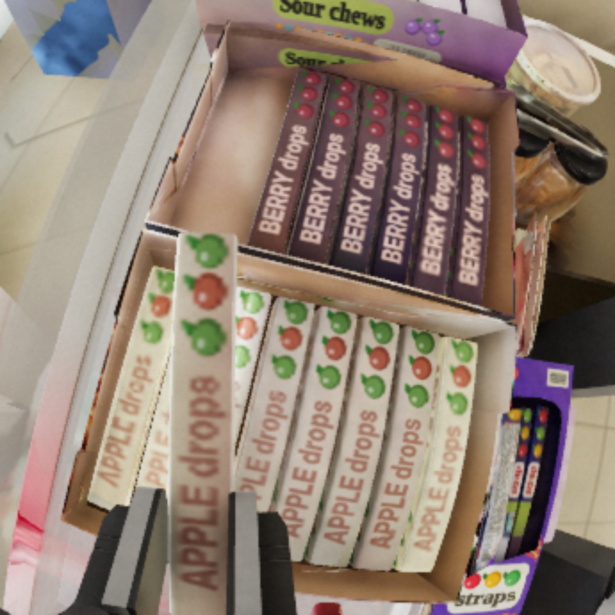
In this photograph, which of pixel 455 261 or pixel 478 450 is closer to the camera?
pixel 478 450

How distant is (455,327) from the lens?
7.04 inches

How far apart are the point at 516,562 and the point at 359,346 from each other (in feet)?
1.646

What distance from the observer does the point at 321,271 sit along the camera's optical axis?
0.162 m

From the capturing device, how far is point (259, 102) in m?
0.208

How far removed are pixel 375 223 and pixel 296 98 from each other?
7.2 centimetres

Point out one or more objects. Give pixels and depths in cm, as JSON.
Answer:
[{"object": "dark purple candy box", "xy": [343, 98], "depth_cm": 19.5}, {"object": "white candy box", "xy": [213, 450], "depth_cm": 10.0}]

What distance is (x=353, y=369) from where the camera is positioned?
0.566 ft

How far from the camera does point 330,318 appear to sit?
17.4 centimetres

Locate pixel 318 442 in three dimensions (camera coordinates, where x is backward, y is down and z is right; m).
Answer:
(-0.164, 0.053, 0.005)

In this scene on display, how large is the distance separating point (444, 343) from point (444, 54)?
0.447ft

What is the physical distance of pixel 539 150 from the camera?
1.616 feet

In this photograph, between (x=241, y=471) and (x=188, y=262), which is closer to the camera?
(x=188, y=262)

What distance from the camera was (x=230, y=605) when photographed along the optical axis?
7.0cm

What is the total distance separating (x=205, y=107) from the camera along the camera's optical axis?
0.613 ft

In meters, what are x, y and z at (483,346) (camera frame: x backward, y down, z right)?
(-0.178, 0.019, 0.077)

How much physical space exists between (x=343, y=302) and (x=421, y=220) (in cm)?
5.2

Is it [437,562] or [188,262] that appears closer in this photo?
[188,262]
